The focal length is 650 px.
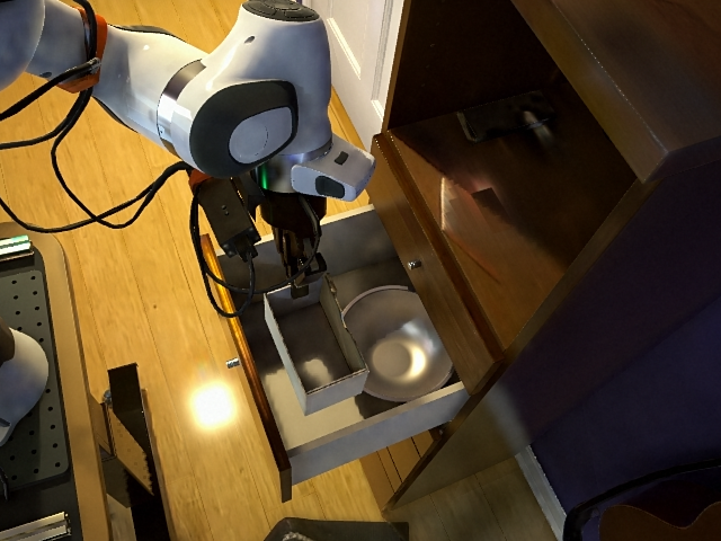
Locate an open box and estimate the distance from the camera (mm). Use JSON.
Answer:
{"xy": [299, 326], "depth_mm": 871}

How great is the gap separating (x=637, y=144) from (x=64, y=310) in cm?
82.3

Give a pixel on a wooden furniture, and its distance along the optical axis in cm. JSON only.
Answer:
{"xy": [468, 347], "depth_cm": 79.8}

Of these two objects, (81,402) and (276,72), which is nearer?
(276,72)

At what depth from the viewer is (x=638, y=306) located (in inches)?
29.35

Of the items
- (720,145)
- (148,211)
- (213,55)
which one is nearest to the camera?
(720,145)

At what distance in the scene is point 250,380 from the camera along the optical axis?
83.4 cm

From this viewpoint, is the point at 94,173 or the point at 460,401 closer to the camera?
the point at 460,401

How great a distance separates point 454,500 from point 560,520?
27.3 cm

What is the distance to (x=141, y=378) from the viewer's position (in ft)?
5.947

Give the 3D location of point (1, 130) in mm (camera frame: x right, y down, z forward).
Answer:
(-1170, -458, 2174)

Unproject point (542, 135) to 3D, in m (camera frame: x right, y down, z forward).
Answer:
(0.251, -0.185, 0.894)

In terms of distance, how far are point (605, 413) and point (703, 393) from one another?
311 mm

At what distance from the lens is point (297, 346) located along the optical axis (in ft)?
2.816

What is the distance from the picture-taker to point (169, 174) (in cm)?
71.6

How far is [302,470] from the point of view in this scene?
0.913 m

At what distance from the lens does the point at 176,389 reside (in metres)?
1.805

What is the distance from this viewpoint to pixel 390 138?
2.857 feet

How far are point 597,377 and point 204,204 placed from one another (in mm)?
762
